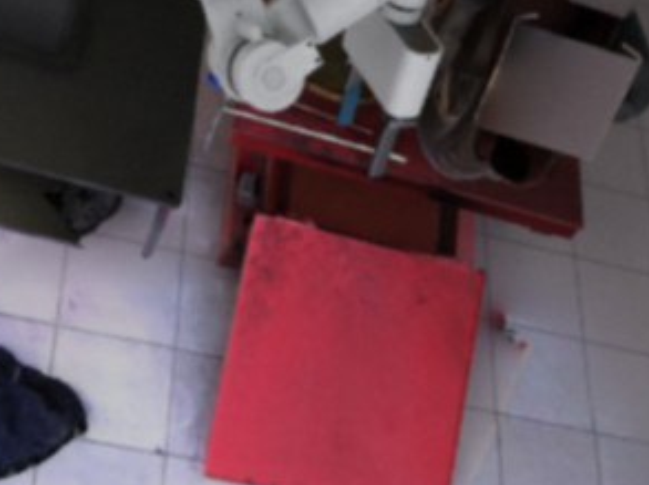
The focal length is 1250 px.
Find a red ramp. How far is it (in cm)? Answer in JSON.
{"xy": [289, 419], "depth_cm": 205.5}
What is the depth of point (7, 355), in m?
1.966
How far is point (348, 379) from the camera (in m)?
2.091
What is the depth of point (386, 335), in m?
2.117
